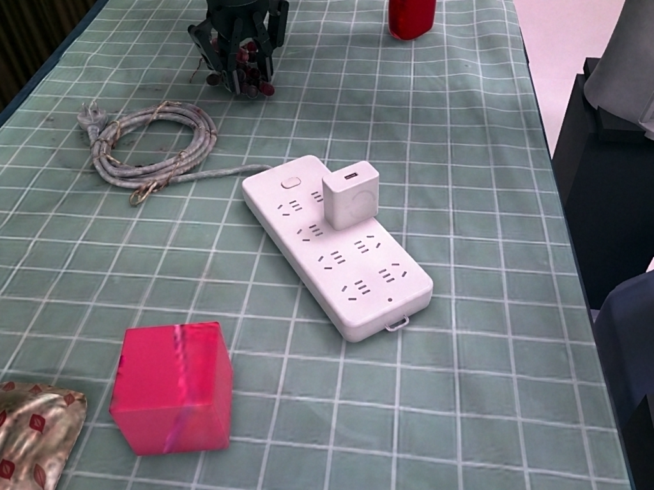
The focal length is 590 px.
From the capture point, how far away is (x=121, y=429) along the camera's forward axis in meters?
0.42

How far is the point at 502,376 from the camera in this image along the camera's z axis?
1.587 feet

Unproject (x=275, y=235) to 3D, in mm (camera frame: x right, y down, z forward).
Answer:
(-51, -9, 581)

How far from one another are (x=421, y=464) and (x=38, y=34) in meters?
1.11

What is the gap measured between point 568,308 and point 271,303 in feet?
0.89

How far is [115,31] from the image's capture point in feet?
3.16

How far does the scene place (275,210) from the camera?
23.48 inches

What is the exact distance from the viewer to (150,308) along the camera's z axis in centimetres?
55.1

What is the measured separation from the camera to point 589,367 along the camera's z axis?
0.49m

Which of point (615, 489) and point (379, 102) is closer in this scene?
point (615, 489)

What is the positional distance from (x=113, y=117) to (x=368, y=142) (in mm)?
344

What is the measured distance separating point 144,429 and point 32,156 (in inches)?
17.96

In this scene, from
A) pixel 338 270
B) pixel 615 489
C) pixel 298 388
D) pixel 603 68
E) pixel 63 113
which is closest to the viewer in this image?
pixel 615 489

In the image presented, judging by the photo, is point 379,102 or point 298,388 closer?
point 298,388

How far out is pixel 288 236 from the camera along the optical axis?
0.57m

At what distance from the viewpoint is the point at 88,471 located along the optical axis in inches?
17.50

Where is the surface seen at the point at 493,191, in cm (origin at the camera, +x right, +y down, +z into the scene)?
(18.3, -5.9, 64.6)

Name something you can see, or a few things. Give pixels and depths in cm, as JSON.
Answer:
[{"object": "gray coiled power cord", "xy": [144, 117], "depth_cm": 75.0}, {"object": "white adapter", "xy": [343, 209], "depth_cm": 55.3}, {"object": "white power strip", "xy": [290, 194], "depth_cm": 61.3}, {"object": "pink block", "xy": [165, 375], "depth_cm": 41.8}, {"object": "power strip cable", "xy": [188, 177], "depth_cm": 67.5}]
